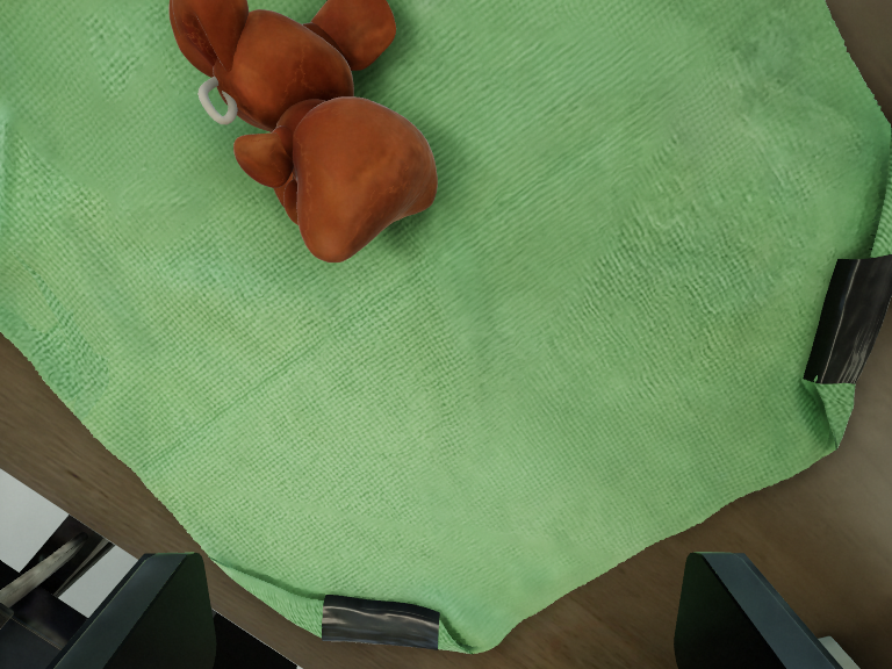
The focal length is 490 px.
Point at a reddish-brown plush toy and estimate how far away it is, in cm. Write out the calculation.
Pixel: (342, 137)
Edge pixels: (280, 14), (349, 257)
Size in the image = sqrt((349 - 280)^2 + (257 - 14)^2) = 253 px
Actual size ≈ 6.6 cm
Distance from the camera = focal length * actual size / size in the image = 490 * 6.6 / 253 = 12.8 cm
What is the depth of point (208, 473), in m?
0.195
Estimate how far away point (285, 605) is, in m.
0.204
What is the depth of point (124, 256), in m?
0.177
